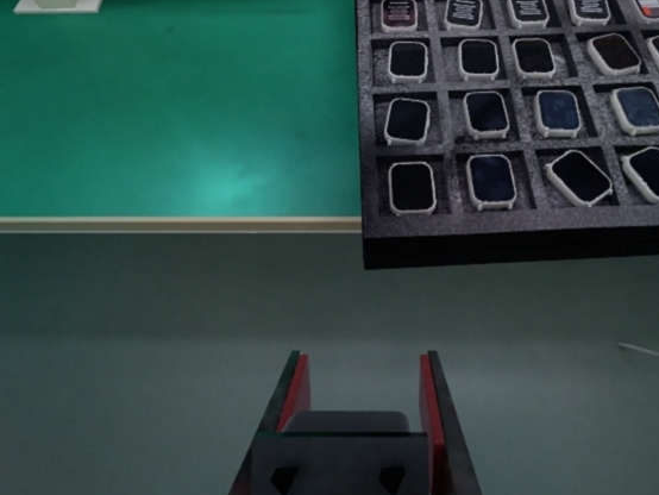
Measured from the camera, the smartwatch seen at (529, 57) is 40.6 cm away.
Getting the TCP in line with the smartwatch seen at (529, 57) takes 15.4 cm to the right and 14.5 cm up.
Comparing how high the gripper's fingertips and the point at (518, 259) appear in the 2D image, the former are lower.
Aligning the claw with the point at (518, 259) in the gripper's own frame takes 13.6 cm to the right and 4.3 cm down.
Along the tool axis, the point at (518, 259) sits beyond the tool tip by 22.5 cm.
